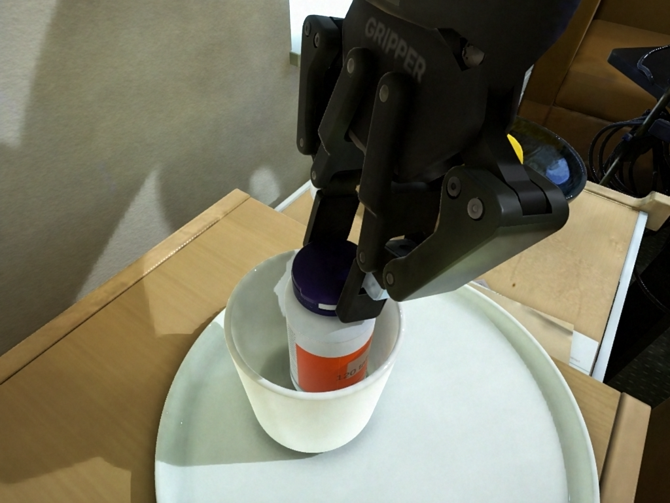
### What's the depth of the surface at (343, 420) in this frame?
221 millimeters

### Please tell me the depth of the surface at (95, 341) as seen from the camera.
322 millimeters

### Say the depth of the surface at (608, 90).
1374 millimeters

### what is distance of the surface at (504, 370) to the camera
312 millimeters

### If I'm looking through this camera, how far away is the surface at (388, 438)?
276 millimeters

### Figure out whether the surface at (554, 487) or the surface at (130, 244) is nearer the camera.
the surface at (554, 487)

